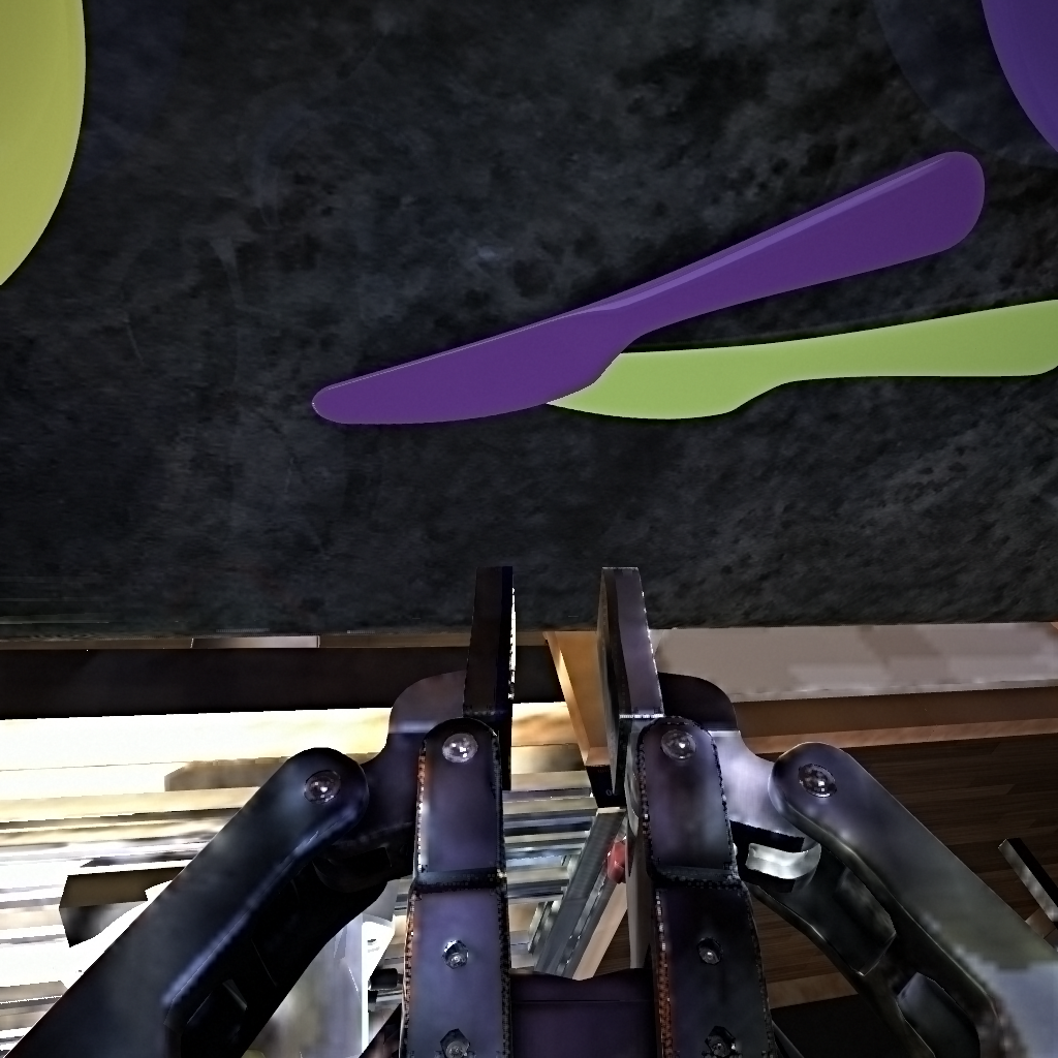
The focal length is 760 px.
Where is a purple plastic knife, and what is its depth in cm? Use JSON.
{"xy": [893, 231], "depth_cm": 18.8}
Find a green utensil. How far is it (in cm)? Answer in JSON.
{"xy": [988, 340], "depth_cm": 21.7}
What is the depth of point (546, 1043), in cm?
8.5
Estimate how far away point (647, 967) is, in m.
0.097
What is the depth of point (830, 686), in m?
0.483
